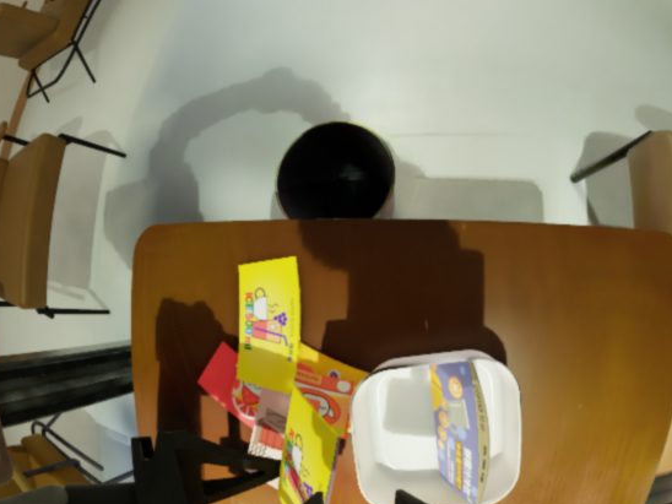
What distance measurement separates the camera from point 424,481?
24.1cm

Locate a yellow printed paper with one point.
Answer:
[301, 475]

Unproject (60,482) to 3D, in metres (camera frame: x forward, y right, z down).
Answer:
(0.695, -0.950, 0.772)

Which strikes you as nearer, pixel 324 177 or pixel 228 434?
pixel 228 434

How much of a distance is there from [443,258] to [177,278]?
0.876 feet

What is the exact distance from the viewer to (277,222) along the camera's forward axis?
0.310 m

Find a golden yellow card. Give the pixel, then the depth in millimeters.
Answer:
(318,366), 282 millimeters

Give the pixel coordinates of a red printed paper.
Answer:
(225, 373)

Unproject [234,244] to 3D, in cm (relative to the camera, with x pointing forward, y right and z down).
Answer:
(32.0, -9.8, -0.7)

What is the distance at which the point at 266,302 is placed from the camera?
297 mm

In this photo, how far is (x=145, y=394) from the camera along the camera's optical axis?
338 mm

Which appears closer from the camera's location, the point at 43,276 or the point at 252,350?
the point at 252,350

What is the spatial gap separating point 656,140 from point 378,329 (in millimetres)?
581

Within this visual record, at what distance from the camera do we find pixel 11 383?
0.325 m

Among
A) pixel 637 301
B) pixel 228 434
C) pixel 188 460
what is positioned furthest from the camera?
pixel 228 434

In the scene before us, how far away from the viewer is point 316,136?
0.719m

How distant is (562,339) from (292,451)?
0.745 feet

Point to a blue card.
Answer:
(450, 397)

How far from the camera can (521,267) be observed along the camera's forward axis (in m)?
0.249

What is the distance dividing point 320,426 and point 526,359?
0.602 ft

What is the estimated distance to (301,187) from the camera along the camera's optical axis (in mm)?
803
